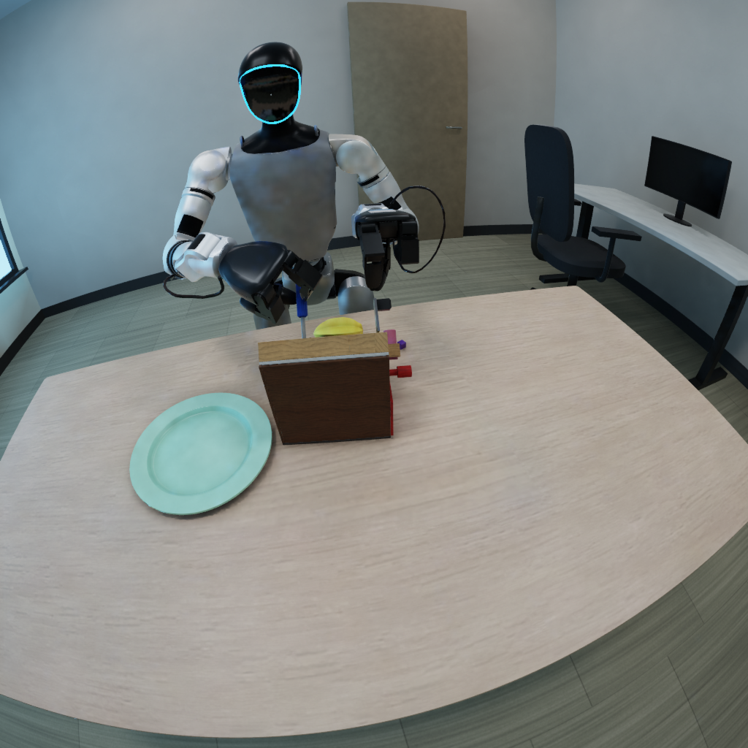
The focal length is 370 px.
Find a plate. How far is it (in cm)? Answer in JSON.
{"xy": [207, 472], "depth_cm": 50.2}
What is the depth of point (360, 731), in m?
0.638
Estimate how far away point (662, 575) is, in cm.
33.1
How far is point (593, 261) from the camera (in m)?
1.609
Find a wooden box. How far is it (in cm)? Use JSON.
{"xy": [353, 381], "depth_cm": 47.8}
